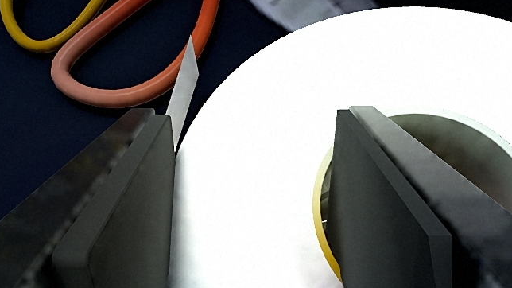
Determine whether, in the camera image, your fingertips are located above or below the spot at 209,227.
above
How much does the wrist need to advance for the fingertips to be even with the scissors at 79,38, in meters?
0.138
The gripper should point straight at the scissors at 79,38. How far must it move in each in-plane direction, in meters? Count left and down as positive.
0.083, -0.007
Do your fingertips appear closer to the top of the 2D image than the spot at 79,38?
no
